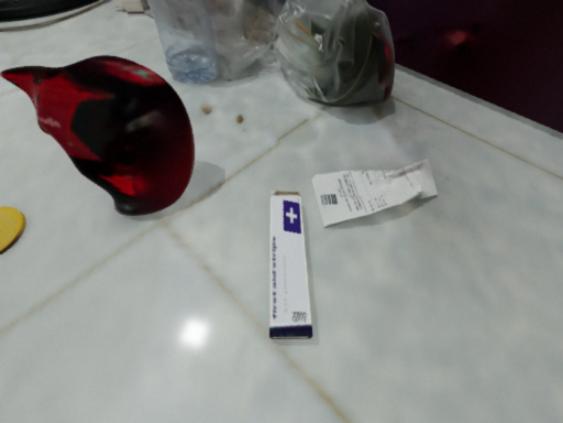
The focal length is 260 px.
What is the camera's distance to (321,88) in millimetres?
370

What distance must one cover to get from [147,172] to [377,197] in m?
0.239

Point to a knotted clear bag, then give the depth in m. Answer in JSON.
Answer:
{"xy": [361, 67], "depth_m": 0.321}

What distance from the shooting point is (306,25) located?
1.158ft

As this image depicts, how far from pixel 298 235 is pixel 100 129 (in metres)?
0.197

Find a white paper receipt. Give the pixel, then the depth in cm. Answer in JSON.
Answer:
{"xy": [414, 183], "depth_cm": 30.6}

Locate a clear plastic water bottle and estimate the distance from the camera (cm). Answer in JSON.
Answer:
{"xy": [188, 52], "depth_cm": 40.1}

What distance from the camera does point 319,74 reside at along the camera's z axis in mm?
362

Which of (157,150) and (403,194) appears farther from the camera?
(403,194)

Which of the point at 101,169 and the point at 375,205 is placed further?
the point at 375,205

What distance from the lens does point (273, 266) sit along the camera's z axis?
237mm

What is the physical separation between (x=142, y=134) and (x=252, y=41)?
316 mm

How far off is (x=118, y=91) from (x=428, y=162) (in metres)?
0.357

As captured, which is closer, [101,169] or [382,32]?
[101,169]

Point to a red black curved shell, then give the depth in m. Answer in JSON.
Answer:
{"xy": [91, 104], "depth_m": 0.215}

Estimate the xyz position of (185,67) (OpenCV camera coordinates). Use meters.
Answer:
(-0.154, -0.230, 0.415)

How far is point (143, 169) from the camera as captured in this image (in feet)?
0.818

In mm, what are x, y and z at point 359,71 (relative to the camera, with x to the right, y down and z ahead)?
(97, -175, 323)

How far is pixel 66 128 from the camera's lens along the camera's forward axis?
211 millimetres

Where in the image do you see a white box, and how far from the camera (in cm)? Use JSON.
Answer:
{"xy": [283, 313], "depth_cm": 21.4}

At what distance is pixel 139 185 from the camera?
0.258m

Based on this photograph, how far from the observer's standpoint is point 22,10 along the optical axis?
555mm
